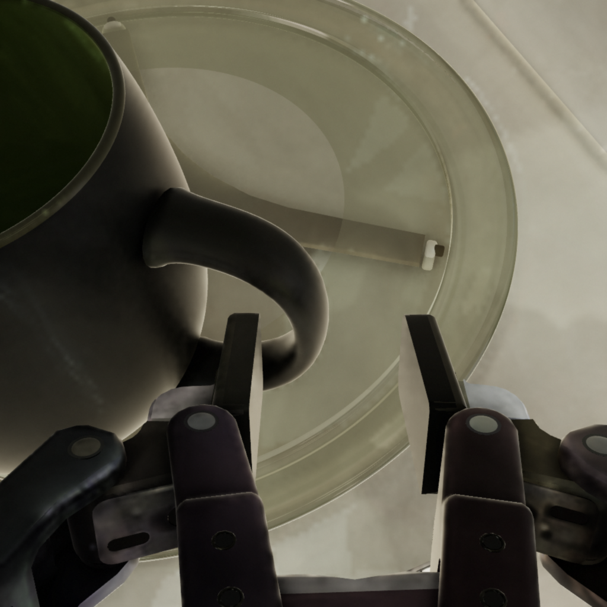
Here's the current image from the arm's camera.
In this picture, how far from the camera is the spot at pixel 105,469?

Approx. 11.3 cm

How far is the spot at pixel 258,417 located from the spot at pixel 360,509?

Approx. 7.6 cm

Which sits in front relative to the camera, the spot at pixel 258,417 or the spot at pixel 18,508?

The spot at pixel 18,508

Is the spot at pixel 360,509 farther from the camera than the spot at pixel 210,202? Write 1 for yes and 0 for no.

1

